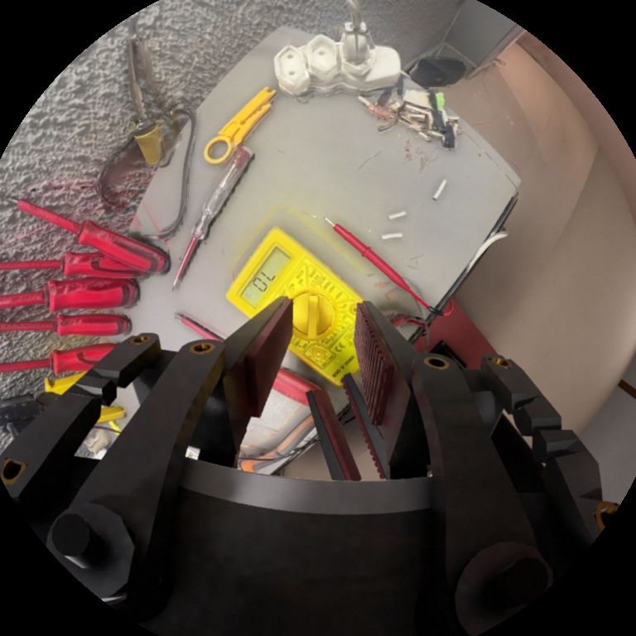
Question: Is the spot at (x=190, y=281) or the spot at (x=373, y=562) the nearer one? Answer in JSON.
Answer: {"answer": "spot at (x=373, y=562)"}

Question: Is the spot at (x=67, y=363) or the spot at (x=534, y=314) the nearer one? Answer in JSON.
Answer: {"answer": "spot at (x=67, y=363)"}

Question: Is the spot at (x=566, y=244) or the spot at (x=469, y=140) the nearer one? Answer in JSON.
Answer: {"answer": "spot at (x=469, y=140)"}

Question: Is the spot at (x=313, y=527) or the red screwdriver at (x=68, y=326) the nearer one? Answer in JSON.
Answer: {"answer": "spot at (x=313, y=527)"}

